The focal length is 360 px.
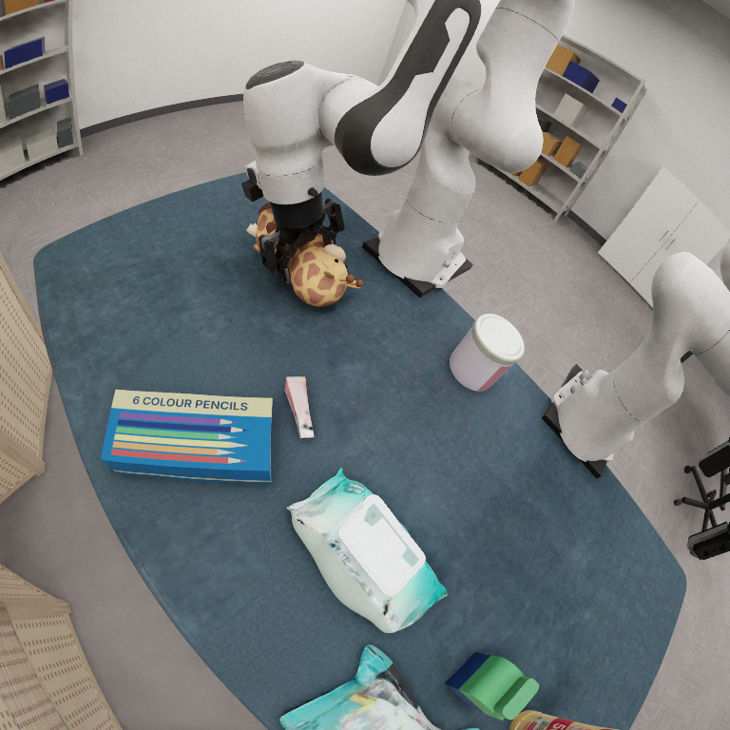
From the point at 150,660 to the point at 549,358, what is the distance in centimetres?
226.6

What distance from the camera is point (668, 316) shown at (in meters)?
0.372

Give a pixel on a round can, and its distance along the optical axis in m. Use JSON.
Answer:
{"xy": [469, 371], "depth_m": 0.572}

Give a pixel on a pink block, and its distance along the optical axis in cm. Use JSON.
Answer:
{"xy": [303, 421], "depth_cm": 47.4}

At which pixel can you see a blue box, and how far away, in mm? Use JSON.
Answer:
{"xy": [205, 447], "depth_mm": 383}

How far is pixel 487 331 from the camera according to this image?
0.543 meters

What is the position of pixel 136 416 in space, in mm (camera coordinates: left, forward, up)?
(279, 375, -63)

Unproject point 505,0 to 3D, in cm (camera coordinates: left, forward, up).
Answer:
(-20.4, 30.0, 53.1)

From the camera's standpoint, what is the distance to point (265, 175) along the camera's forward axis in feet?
1.297

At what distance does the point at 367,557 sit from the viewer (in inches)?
13.95

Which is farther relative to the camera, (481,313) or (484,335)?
(481,313)

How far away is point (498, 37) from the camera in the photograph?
0.339 m

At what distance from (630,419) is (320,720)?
61.1 centimetres

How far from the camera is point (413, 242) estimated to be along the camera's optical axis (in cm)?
64.5

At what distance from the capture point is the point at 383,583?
341 mm

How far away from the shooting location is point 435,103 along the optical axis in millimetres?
313

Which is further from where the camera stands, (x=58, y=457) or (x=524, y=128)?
(x=58, y=457)

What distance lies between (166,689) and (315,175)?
1.345 meters

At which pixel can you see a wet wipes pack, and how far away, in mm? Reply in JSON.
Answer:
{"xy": [350, 530], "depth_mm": 367}

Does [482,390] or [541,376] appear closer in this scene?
[482,390]

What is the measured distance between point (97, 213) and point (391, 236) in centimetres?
201.1
